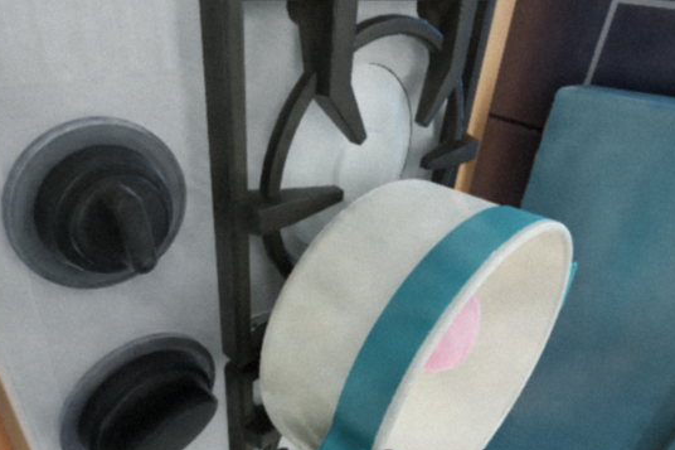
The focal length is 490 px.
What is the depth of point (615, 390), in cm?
24.9
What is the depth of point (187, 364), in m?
0.176
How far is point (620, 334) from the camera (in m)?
0.239
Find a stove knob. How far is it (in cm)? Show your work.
Location: (86, 192)
Edges: (101, 273), (105, 145)
Span in the image = √((105 - 101)² + (273 - 145)²) = 128 px
Real span ≈ 3.5 cm
Depth = focal length · real span / span in the image = 490 · 3.5 / 128 = 13.4 cm
